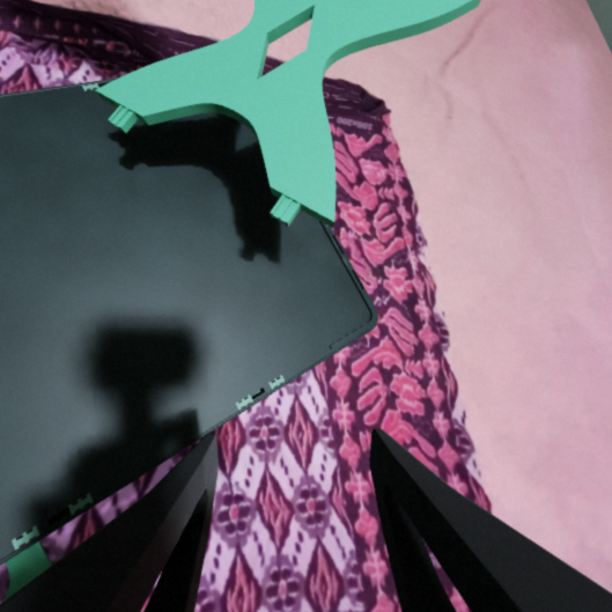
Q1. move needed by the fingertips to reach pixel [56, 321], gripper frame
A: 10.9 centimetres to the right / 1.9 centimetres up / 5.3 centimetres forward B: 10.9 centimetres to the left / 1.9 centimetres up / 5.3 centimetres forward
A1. B: 10.9 centimetres to the left / 1.9 centimetres up / 5.3 centimetres forward

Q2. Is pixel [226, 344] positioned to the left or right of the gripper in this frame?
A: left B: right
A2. A: left

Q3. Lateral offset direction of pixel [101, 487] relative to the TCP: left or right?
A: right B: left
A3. B: left

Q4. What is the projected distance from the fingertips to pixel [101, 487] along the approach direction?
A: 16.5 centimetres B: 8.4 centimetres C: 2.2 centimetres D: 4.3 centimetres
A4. C: 2.2 centimetres

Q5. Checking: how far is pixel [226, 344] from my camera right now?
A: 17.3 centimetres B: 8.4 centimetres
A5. A: 17.3 centimetres

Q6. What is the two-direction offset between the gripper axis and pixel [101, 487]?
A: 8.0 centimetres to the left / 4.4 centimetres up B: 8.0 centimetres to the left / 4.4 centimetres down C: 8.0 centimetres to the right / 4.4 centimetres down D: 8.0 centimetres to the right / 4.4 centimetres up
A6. B: 8.0 centimetres to the left / 4.4 centimetres down

